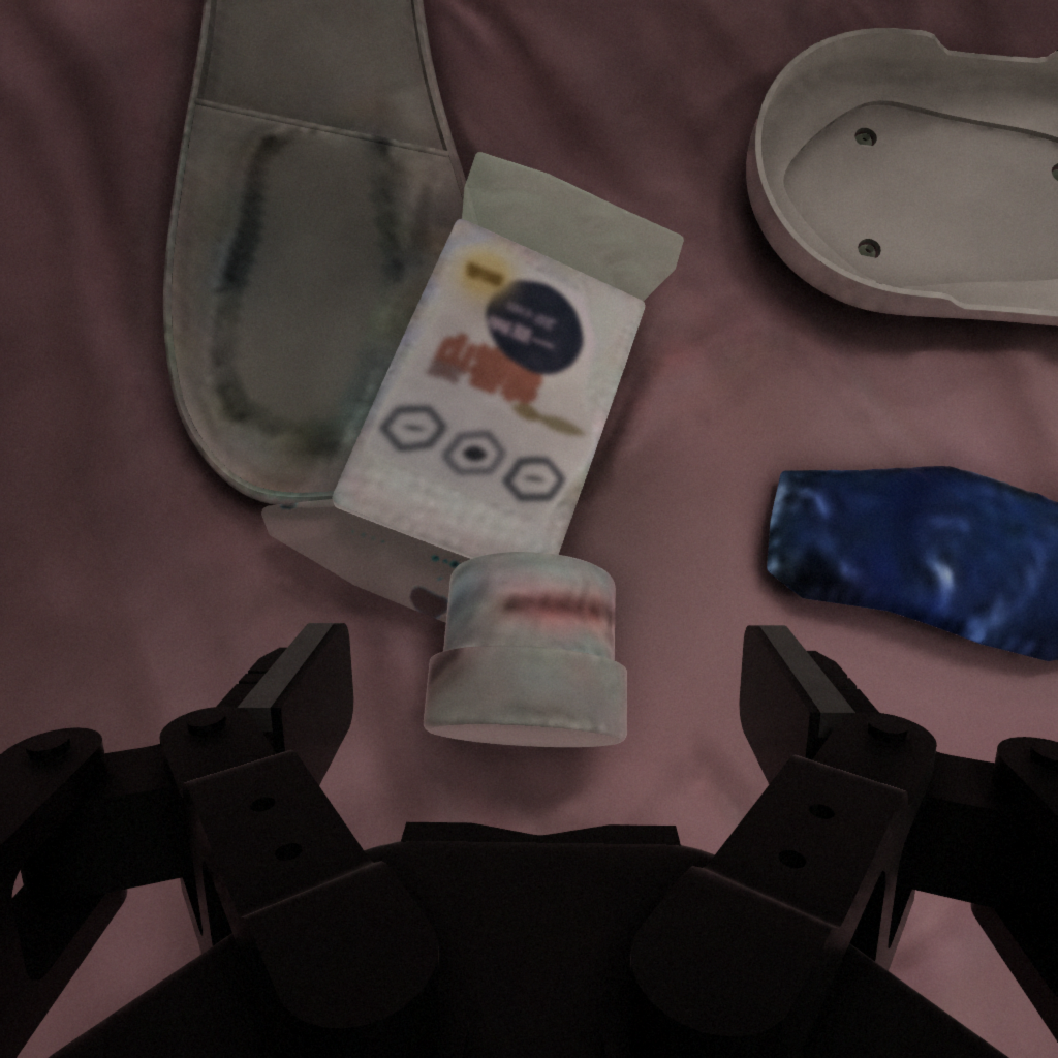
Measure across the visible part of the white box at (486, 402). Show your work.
Real span: about 16.0 cm
Opposite edges: (373, 592), (608, 201)
Span in the image = sqrt((608 - 373)^2 + (592 - 201)^2) = 456 px
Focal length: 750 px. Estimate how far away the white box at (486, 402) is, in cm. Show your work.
Depth = focal length * real span / span in the image = 750 * 16.0 / 456 = 26.3 cm
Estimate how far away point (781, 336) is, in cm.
26.9
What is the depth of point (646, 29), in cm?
29.8
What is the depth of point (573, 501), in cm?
24.2
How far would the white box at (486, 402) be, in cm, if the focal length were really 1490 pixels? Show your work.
Depth = focal length * real span / span in the image = 1490 * 16.0 / 456 = 52.3 cm
